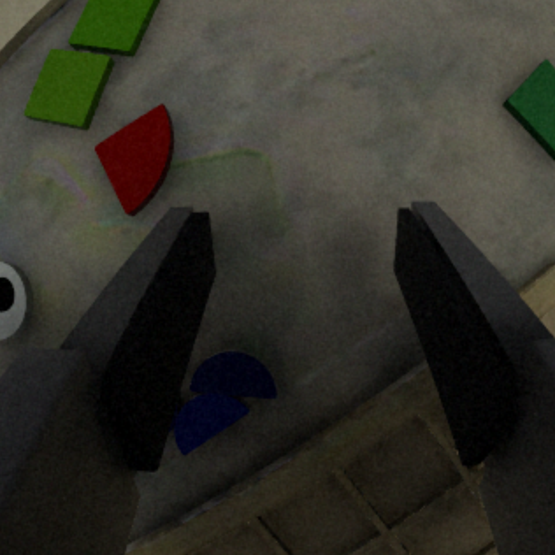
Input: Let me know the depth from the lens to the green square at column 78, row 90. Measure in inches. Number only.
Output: 5.1
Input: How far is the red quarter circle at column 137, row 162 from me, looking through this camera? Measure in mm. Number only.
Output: 128
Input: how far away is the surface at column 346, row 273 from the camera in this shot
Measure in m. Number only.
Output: 0.129
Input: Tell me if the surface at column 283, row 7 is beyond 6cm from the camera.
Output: yes
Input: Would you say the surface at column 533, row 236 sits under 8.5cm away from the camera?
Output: no
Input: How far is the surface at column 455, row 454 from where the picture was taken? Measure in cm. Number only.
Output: 11.9
